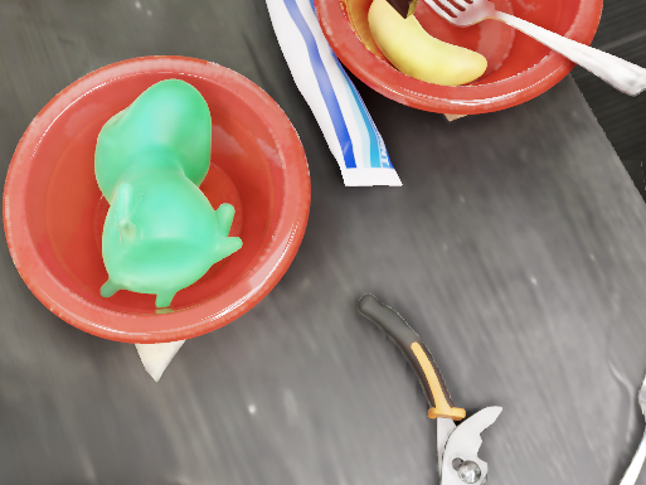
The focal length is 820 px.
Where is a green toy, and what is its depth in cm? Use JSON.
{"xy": [174, 241], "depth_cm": 41.5}
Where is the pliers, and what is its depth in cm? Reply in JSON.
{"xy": [461, 451], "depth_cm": 45.4}
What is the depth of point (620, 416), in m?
0.47
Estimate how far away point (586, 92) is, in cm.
132.5
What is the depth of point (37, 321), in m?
0.50
